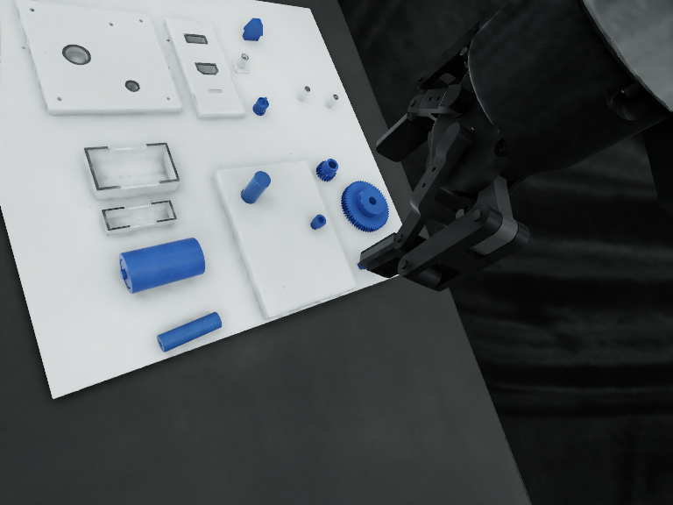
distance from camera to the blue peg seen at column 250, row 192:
38.8 cm.
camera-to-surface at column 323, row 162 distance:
47.5 cm.
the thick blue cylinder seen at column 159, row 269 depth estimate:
32.3 cm.
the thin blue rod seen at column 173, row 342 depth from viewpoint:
32.6 cm.
